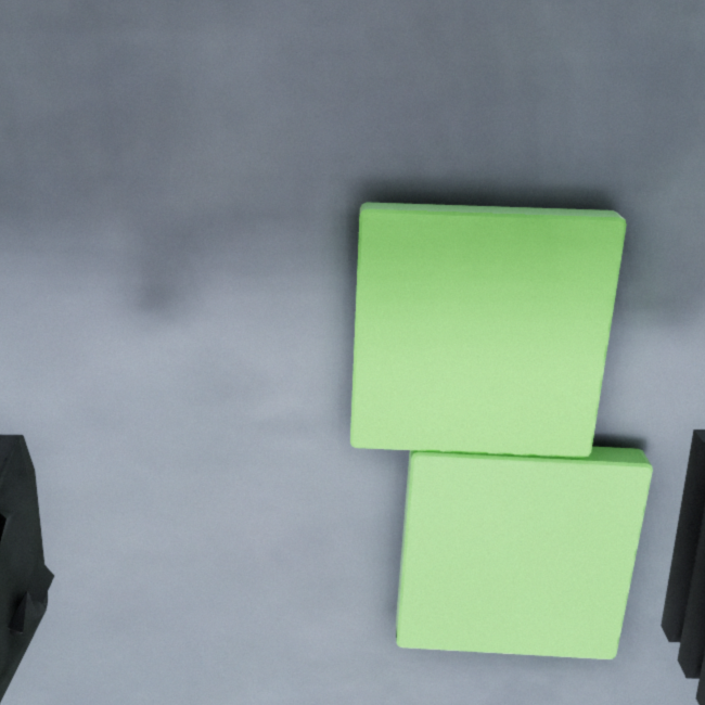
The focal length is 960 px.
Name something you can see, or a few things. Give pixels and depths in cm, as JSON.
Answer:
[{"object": "green square tile", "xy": [454, 336], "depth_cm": 10.1}]

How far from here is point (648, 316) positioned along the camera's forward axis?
104 mm

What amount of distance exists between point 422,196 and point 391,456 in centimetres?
3.0

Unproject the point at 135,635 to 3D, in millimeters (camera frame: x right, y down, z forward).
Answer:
(-28, 36, 119)

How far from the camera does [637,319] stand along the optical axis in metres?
0.104

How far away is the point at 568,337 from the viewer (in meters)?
0.100

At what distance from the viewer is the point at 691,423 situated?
0.108 m

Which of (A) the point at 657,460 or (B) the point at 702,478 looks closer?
(B) the point at 702,478

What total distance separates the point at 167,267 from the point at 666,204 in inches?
2.05

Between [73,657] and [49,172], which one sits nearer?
[49,172]

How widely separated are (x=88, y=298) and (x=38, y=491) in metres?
0.025

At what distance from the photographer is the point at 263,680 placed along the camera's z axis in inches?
4.79

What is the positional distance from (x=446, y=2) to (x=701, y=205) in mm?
33

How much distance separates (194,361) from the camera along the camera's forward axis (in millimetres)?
107

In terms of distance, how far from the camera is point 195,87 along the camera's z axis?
0.097 m

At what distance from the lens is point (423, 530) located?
108mm

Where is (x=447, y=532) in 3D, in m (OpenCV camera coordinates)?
(0.011, 0.020, 0.108)
